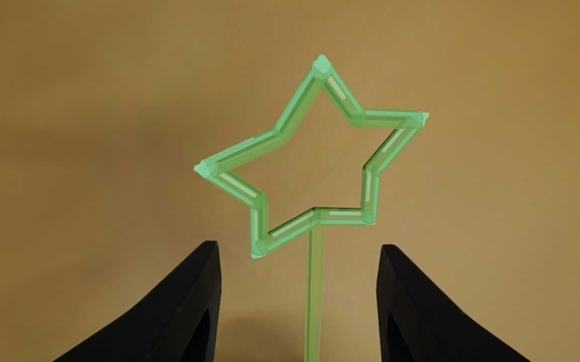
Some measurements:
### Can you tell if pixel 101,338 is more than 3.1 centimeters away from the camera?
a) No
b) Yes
b

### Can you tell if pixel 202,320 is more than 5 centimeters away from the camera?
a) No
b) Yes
b

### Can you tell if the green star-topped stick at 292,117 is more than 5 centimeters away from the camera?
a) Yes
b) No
a

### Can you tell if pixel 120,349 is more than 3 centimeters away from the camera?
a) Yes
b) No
a

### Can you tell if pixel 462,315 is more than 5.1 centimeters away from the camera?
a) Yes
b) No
a

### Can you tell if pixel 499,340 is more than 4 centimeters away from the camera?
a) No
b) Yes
b

